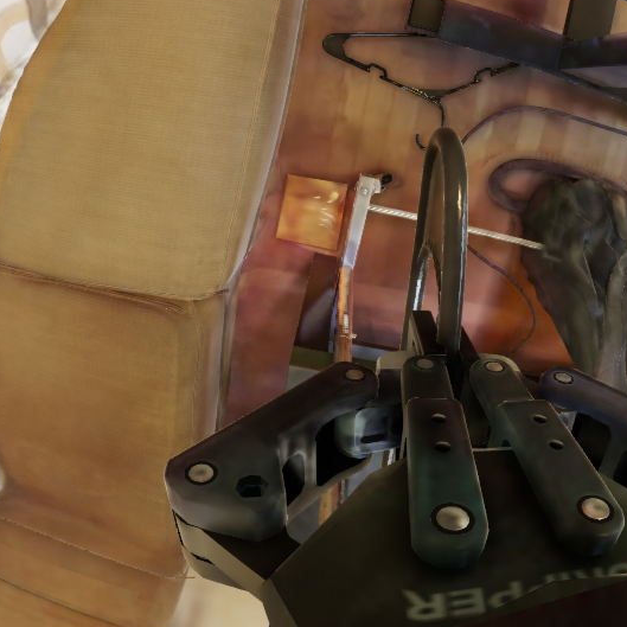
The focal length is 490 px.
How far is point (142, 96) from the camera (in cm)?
46.7
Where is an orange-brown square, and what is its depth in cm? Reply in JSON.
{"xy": [317, 202], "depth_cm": 94.1}
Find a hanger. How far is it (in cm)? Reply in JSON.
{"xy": [433, 96], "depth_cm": 87.7}
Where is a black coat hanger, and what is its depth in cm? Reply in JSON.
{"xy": [443, 158], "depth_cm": 13.0}
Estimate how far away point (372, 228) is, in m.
1.001
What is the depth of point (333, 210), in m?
0.950
